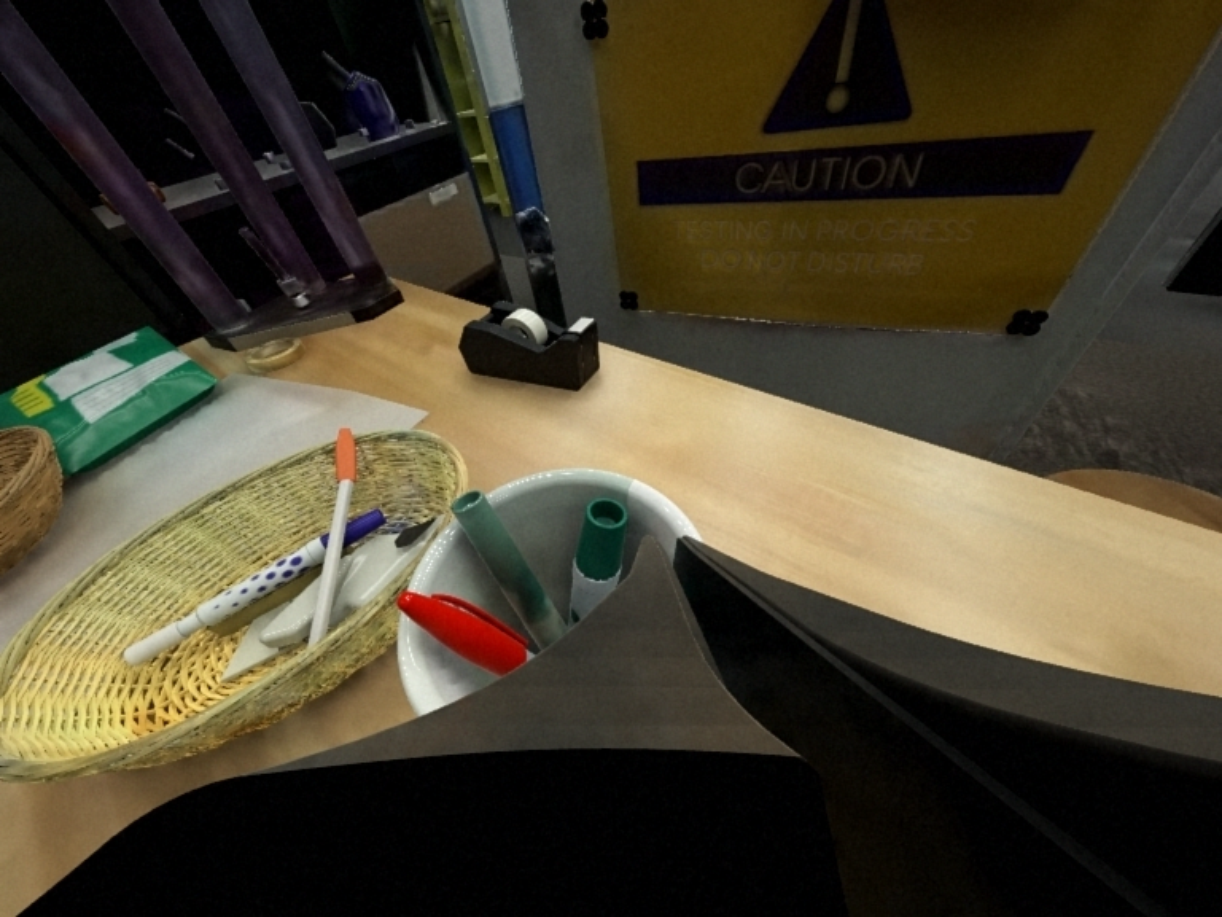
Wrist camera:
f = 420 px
is the black tape dispenser over 100 millimeters wide No.
What is the maximum extent of the black tape dispenser? Use millimeters. 139 millimeters.
between the green cylinder at (492,537) and the green packet which is further from camera The green packet.
how far is the black tape dispenser at (572,363) from the green cylinder at (492,537) in real life
Use millimeters. 280 millimeters.
Distance between the green packet at (108,411) and the polka dot marker at (249,591) please
Use millimeters. 346 millimeters.
